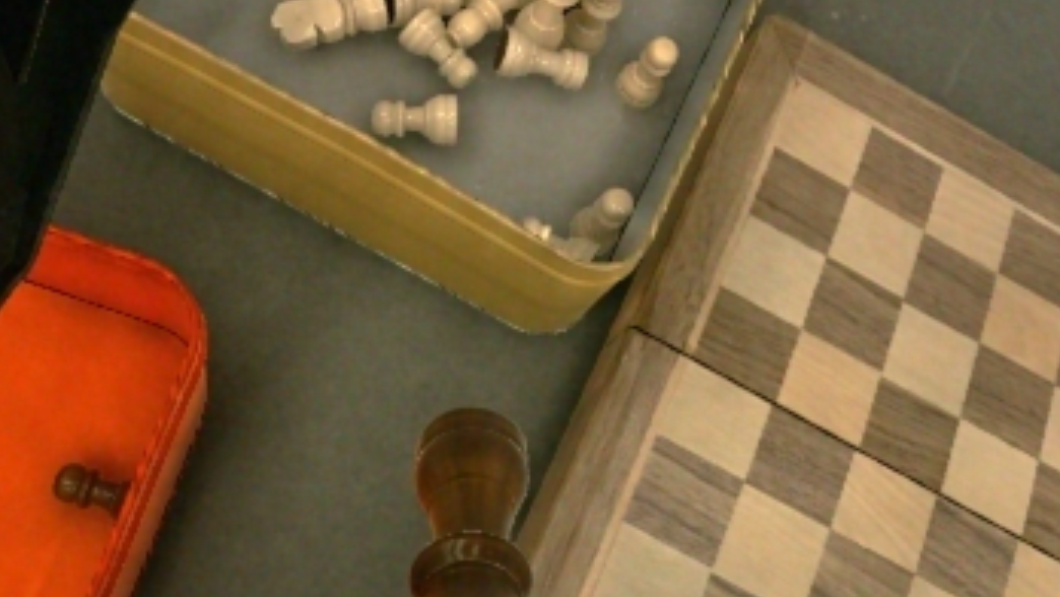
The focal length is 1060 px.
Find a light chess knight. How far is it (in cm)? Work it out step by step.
Location: (296, 28)
Edges: (271, 30), (383, 2)
Size in the image = √((383 − 271)² + (30 − 2)²) = 115 px
Real size ≈ 3.8 cm
Depth = focal length × real size / size in the image = 1060 × 3.8 / 115 = 35.0 cm
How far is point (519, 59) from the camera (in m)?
0.363
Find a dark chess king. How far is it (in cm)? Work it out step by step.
Location: (458, 464)
Edges: (408, 581), (533, 581)
Size in the image = 533 − 408 = 125 px
Real size ≈ 1.7 cm
Depth = focal length × real size / size in the image = 1060 × 1.7 / 125 = 14.4 cm
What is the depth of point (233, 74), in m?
0.294
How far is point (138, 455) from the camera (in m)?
0.305
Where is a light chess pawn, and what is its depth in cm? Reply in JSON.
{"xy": [659, 56], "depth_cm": 36.2}
